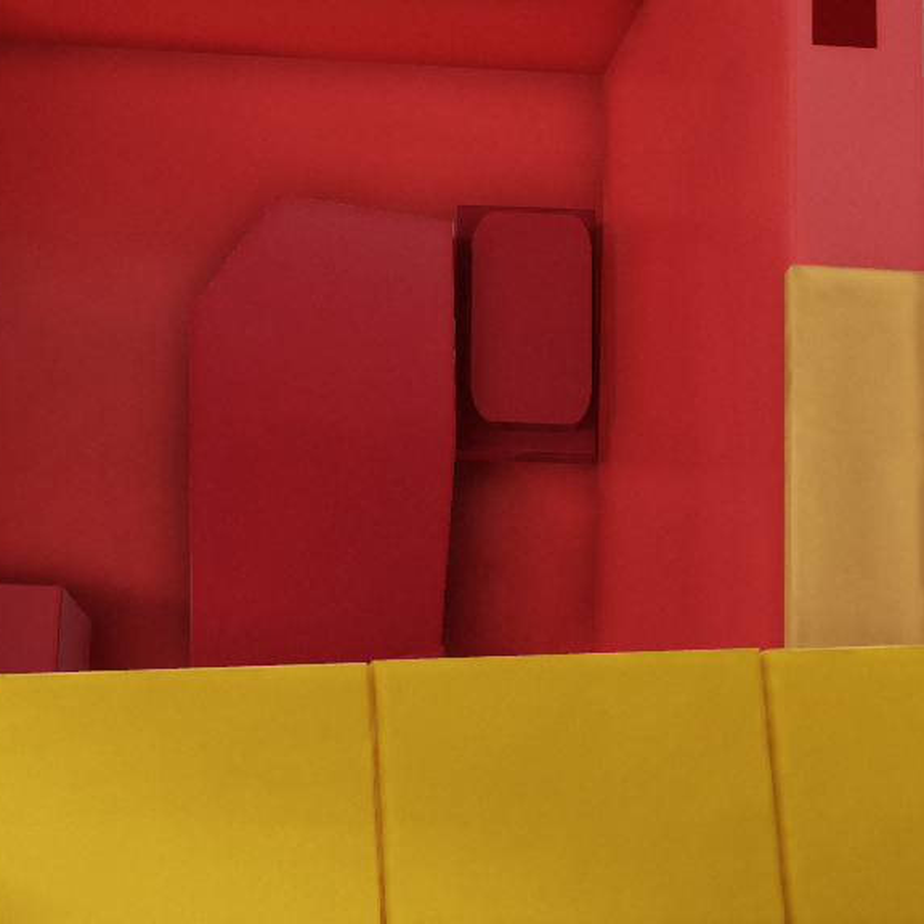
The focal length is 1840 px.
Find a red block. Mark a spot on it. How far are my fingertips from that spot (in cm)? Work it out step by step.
Where the fingertips would meet: pixel (394, 757), depth ≈ 10.5 cm
Red block: pixel (292, 445), depth ≈ 21.0 cm
Forward = object depth − fingertip depth = 21.0 − 10.5 = 10.5 cm
Right of the fingertips ≈ -0.2 cm
Down from the fingertips ≈ -1.9 cm
Total distance = √(forward² + right² + down²) = √(10.5² + (-0.2)² + (-1.9)²) = 10.7 cm
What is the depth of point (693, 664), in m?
0.086
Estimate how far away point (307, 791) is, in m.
0.084
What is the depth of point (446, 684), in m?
0.085
